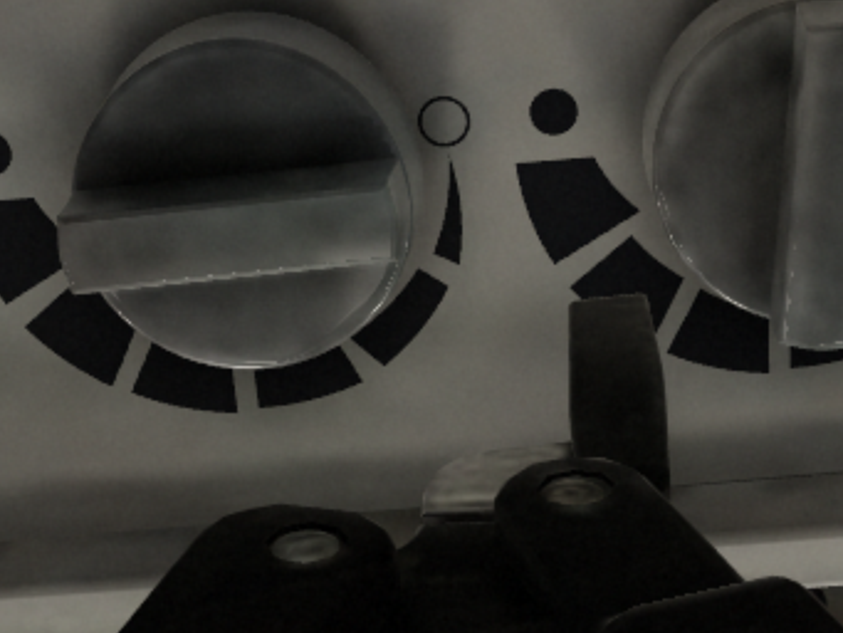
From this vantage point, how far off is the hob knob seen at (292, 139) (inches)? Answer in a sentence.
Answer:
Seen from the camera, the hob knob seen at (292, 139) lies at a depth of 8.2 inches.
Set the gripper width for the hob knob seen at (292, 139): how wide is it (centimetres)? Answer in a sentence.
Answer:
The width across the hob knob seen at (292, 139) works out to 4.0 centimetres.
